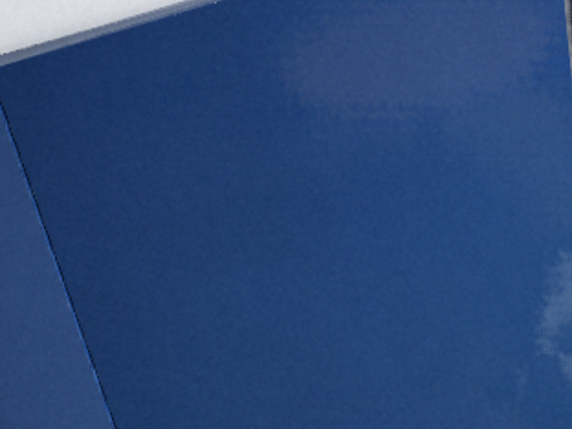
Operator: What's the distance from my viewpoint to the surface at [398, 253]? I need it in cm.
Robot: 107.8
Operator: What depth does the camera see the surface at [558, 48] at? I need it in cm.
Robot: 102.3
Operator: Find the distance between the cupboard door near [266, 263] and the camera. I need it in cm.
Robot: 105.1
